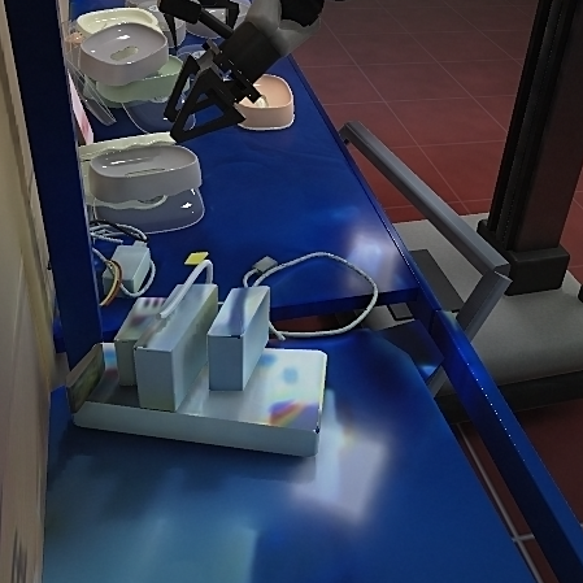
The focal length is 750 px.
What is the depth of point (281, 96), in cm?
119.7
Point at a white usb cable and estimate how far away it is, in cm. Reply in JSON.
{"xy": [265, 270], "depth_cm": 84.1}
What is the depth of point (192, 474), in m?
0.619
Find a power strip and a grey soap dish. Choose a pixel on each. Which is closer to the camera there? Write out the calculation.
Power strip: pixel (226, 355), depth ~ 62.4 cm
Grey soap dish: pixel (111, 187), depth ~ 88.6 cm
Comparison: 62.4 < 88.6
Closer to the camera: power strip
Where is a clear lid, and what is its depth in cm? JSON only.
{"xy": [177, 217], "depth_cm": 90.2}
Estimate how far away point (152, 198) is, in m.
0.907
